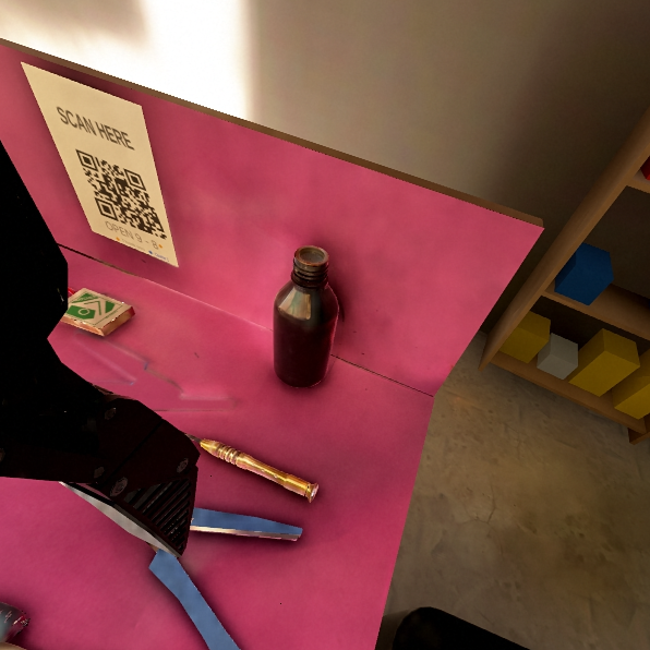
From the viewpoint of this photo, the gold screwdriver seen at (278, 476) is 229 mm away.
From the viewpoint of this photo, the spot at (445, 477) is 986 mm away.
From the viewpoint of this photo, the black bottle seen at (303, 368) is 274 mm away.
